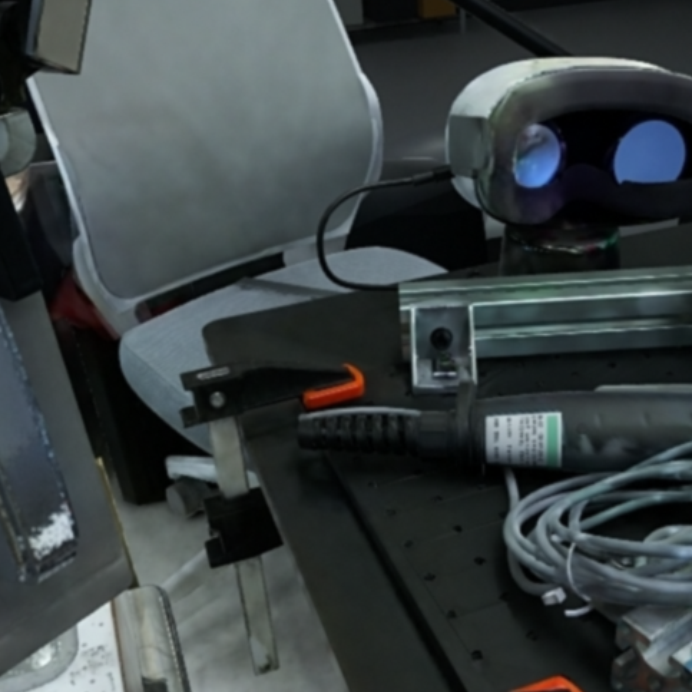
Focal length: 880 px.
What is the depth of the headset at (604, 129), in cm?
55.4
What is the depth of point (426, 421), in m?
0.45
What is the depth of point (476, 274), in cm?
67.5
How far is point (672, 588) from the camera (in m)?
0.30
